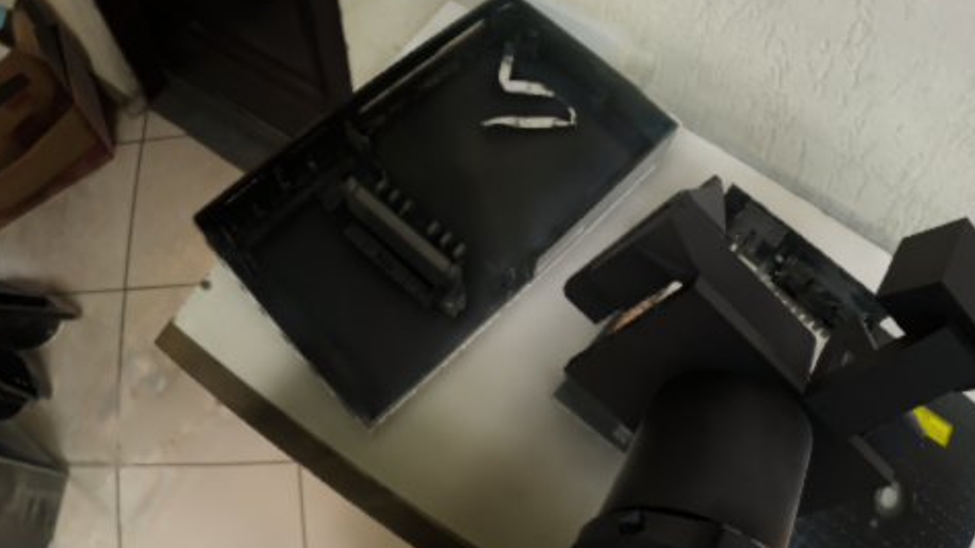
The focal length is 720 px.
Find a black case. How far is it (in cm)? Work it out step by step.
Pixel: (281, 225)
Endpoints: (276, 328), (588, 47)
Apparent span = sqrt((588 - 276)**2 + (328 - 47)**2) = 420 px
Actual span ~ 31.6 cm
Distance = focal length * actual span / apparent span = 720 * 31.6 / 420 = 54.2 cm
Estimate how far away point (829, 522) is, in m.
0.36
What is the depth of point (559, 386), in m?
0.43
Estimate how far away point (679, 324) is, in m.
0.21
